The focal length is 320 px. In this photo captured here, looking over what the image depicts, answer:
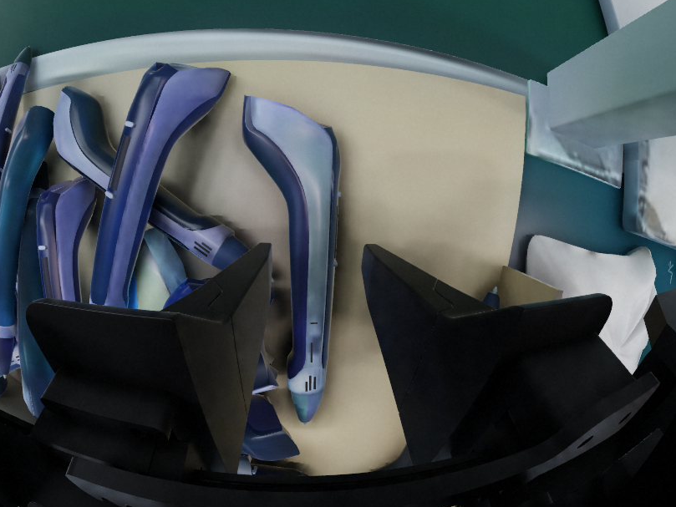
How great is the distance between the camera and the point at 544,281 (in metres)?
0.155

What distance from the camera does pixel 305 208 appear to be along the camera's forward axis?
141 mm

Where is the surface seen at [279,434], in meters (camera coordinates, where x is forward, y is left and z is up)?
(0.144, 0.028, -0.094)

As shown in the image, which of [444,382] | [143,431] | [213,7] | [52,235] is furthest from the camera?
[213,7]

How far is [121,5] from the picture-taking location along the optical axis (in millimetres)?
146

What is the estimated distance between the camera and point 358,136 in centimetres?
15.7

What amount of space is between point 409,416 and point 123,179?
14.5cm

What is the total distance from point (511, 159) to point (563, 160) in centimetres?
3.9

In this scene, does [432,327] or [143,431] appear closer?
[143,431]

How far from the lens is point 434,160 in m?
0.158

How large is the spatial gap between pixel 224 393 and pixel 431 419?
0.046m

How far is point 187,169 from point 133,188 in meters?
0.046

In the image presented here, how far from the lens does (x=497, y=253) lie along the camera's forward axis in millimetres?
168

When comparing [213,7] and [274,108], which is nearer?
[274,108]

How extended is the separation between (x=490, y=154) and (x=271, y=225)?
128 millimetres

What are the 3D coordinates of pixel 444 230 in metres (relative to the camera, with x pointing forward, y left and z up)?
(0.166, -0.058, 0.012)

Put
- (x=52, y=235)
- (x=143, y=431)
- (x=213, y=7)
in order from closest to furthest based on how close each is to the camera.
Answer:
(x=143, y=431), (x=52, y=235), (x=213, y=7)

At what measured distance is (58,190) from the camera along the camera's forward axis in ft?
0.436

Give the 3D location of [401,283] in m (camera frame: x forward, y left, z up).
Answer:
(0.080, -0.016, -0.008)

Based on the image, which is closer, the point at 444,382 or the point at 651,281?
the point at 444,382

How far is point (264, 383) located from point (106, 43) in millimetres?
250

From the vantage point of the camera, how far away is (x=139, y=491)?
0.024m

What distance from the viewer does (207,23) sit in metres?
0.151
